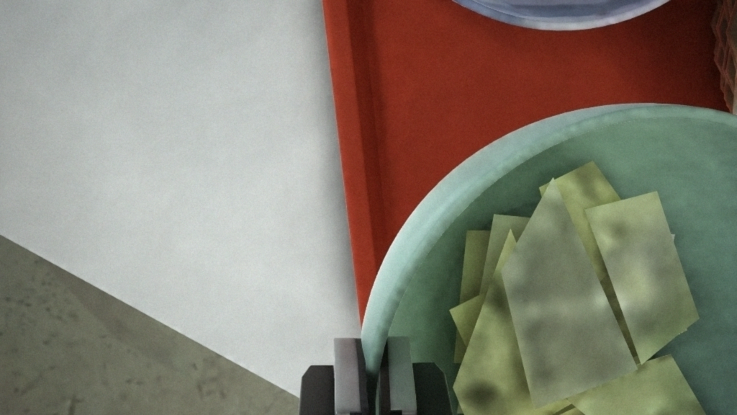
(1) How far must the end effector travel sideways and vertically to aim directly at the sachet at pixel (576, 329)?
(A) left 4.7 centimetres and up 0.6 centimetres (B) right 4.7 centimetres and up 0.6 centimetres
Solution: B
